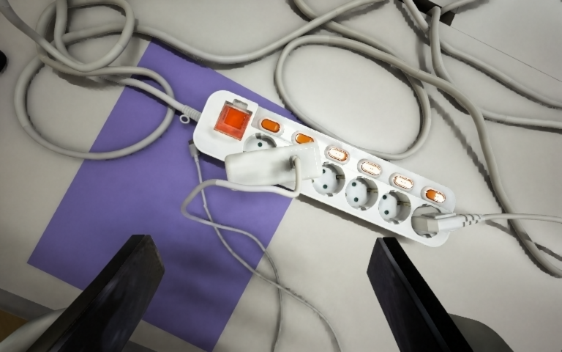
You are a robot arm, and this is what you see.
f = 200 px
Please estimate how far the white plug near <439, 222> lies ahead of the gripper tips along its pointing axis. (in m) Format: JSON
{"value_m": 0.092}
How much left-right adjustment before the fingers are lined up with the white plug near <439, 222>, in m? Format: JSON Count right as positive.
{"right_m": 0.174}
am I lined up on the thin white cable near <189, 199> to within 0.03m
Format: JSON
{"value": false}
